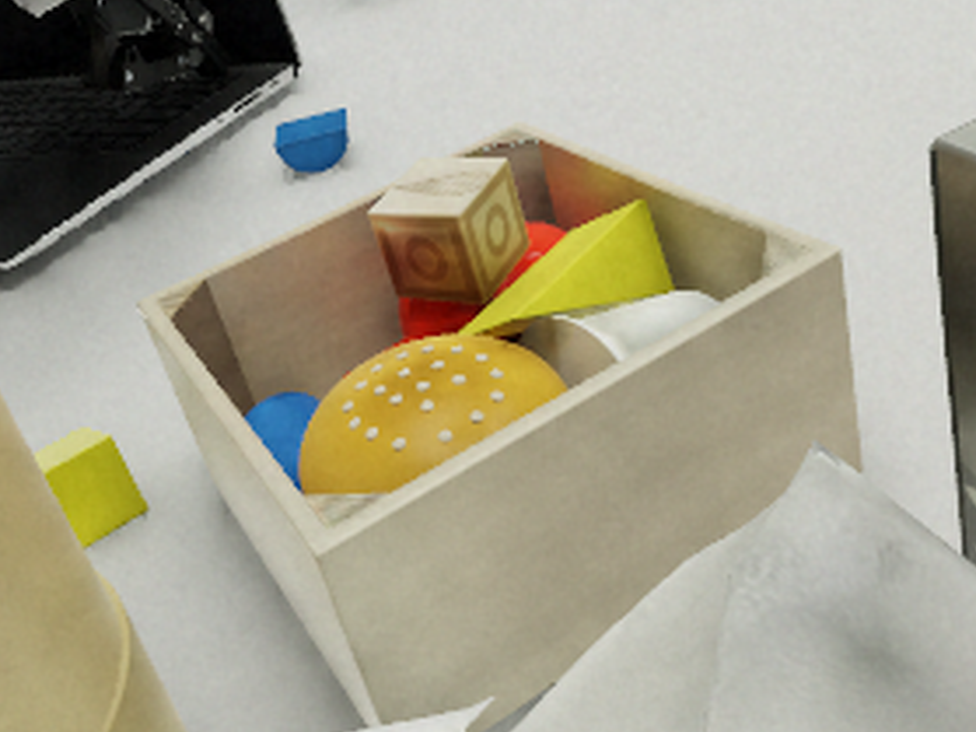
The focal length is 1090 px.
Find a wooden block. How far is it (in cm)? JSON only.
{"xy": [439, 253], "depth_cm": 28.8}
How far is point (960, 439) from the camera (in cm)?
15.1
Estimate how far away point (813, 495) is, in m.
0.138
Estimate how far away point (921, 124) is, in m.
0.415
